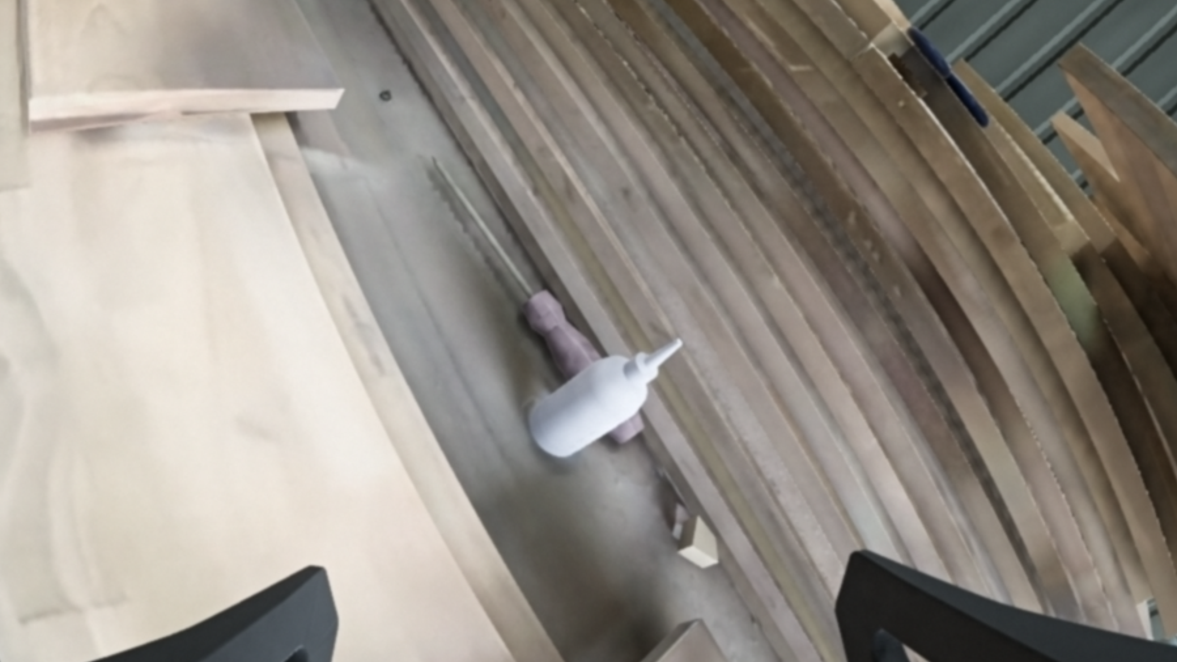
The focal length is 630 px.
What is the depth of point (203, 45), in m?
0.320
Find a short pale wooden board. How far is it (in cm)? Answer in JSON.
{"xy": [194, 30], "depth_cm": 32.1}
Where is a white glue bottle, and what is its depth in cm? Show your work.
Pixel: (569, 408)
Opposite edges: (591, 364), (627, 418)
Apparent size = sqrt((627 - 591)**2 + (418 - 364)**2) = 65 px
Physical size ~ 3.7 cm
Depth = focal length * physical size / apparent size = 630 * 3.7 / 65 = 35.9 cm
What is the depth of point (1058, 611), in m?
0.272
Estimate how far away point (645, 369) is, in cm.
33.8
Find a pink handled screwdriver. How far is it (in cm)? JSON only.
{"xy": [569, 344], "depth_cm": 41.8}
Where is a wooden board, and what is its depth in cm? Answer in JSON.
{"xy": [1161, 177], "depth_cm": 16.4}
